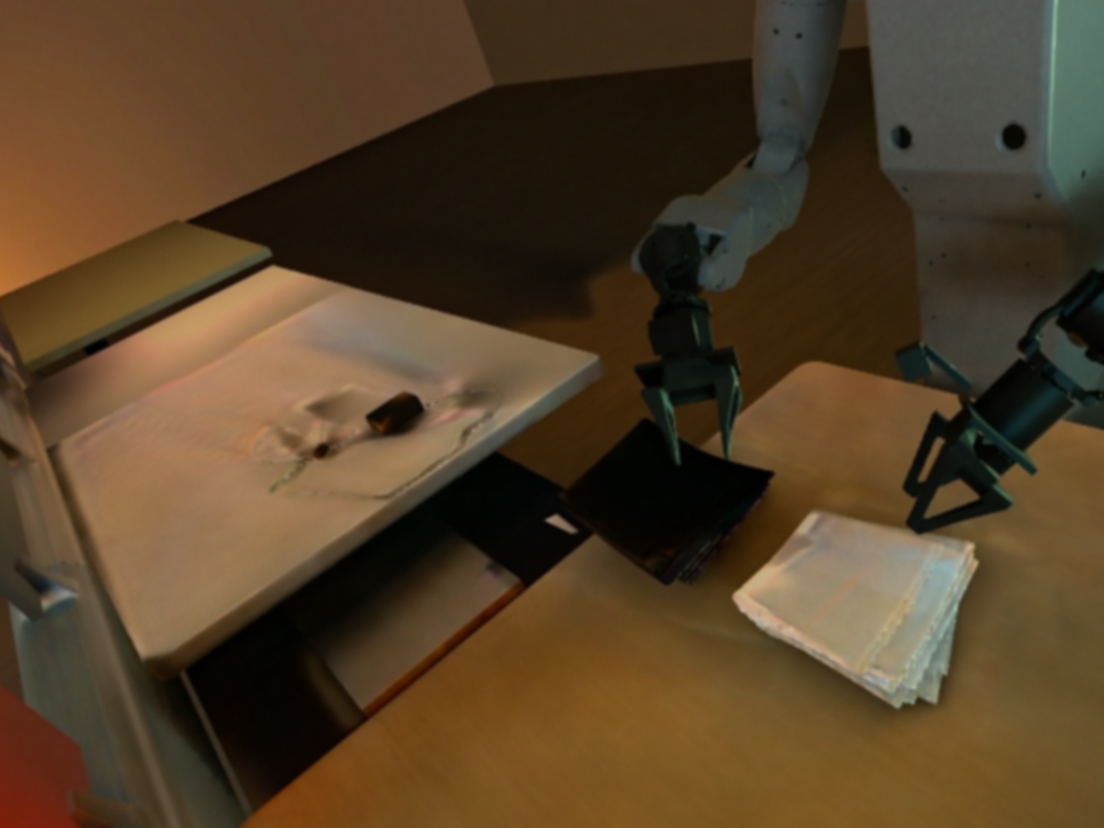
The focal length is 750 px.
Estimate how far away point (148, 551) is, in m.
1.133
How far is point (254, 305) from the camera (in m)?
2.017
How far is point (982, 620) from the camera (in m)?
0.668
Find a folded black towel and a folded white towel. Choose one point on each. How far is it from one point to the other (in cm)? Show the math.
Folded black towel: at (684, 505), depth: about 75.9 cm
Folded white towel: at (868, 622), depth: about 61.9 cm
Offset across the image: about 17.2 cm
Depth offset = 75.9 - 61.9 = 14.0 cm
Distance = sqrt(offset across the image^2 + depth offset^2) = sqrt(17.2^2 + 14.0^2) = 22.2 cm
